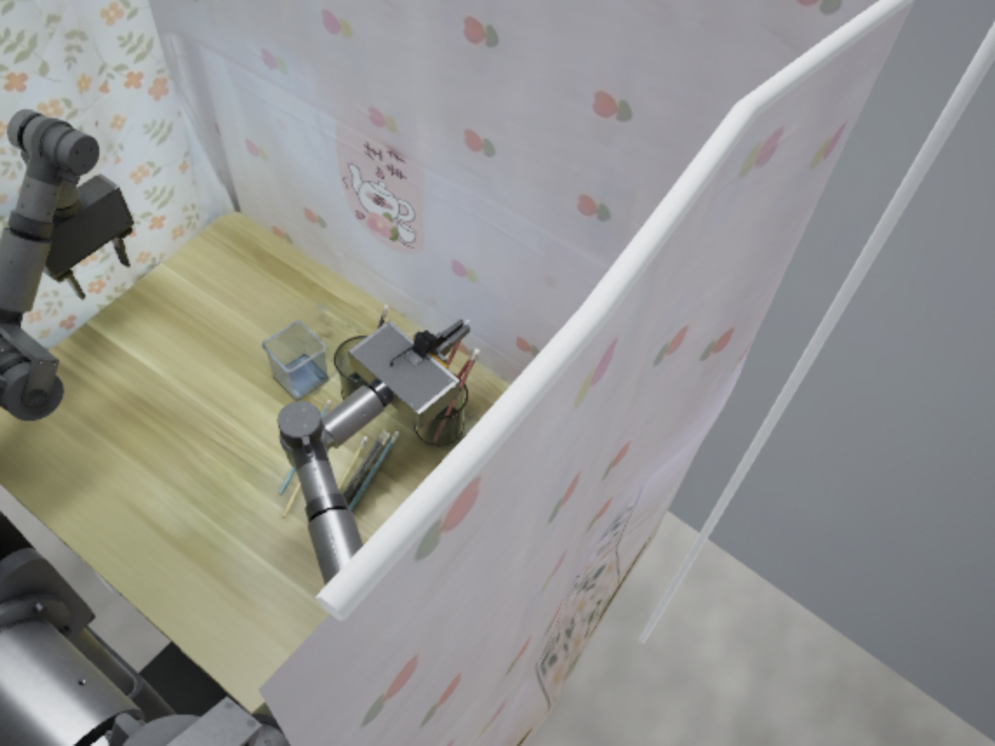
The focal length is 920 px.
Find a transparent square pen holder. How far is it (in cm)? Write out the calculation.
Location: (293, 343)
Edges: (279, 330), (317, 387)
Apparent size = √((317 − 279)² + (387 − 330)²) = 69 px
True size ≈ 11.8 cm
Depth = focal length × true size ÷ apparent size = 920 × 11.8 ÷ 69 = 157.3 cm
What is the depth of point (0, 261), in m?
1.237
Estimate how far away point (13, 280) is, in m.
1.243
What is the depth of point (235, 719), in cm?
74.4
